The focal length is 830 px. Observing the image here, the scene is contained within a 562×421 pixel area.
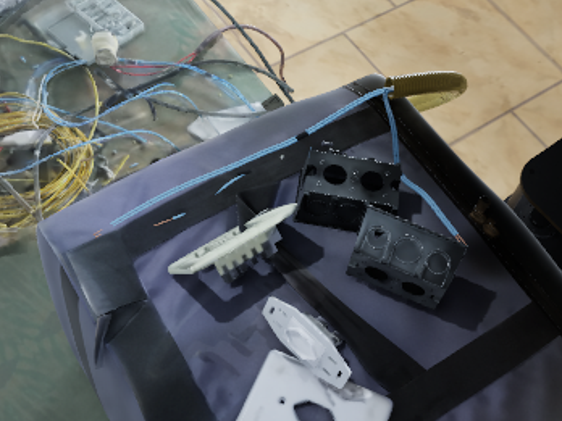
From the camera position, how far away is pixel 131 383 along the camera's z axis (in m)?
0.725

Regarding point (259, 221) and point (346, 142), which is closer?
point (259, 221)

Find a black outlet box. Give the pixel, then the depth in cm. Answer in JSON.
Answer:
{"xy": [323, 197], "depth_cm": 78.1}

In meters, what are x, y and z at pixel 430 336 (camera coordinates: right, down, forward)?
(0.137, 0.116, 0.761)

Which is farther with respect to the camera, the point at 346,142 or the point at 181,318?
the point at 346,142

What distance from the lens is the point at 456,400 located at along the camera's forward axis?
730 mm

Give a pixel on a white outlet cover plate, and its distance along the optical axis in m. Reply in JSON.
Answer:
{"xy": [297, 383], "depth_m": 0.721}

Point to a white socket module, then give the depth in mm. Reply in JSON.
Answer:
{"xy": [318, 350], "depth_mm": 710}

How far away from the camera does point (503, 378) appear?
2.447ft

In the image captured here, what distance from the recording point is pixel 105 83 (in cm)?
133.6

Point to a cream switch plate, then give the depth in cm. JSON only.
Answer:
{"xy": [259, 228], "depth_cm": 73.4}

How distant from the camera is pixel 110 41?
133.4cm

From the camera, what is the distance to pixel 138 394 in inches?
28.33

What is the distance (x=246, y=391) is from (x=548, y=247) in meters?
1.243

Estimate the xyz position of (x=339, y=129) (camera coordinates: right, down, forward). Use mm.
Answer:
(62, -85, 876)

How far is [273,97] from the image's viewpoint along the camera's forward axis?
1353 millimetres

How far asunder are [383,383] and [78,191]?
2.057 ft

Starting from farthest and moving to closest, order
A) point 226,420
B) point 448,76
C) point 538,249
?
point 448,76 → point 538,249 → point 226,420

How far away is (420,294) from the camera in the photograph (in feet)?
2.557

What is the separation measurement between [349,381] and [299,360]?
0.156 feet

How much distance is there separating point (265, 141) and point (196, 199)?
0.332 feet
